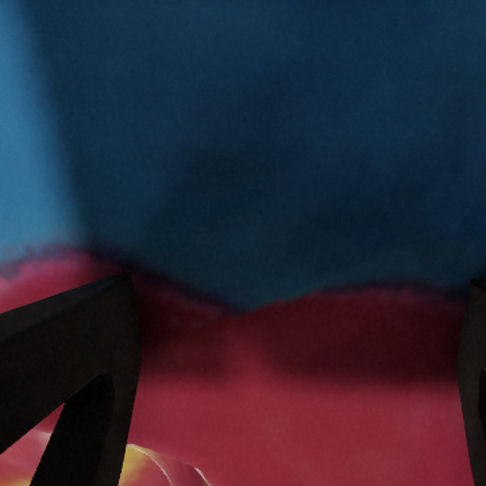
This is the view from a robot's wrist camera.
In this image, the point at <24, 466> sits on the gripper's left.
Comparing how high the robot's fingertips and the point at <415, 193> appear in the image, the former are lower.
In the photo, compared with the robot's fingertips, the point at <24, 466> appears lower.
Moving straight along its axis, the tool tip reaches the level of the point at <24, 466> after 5 centimeters.
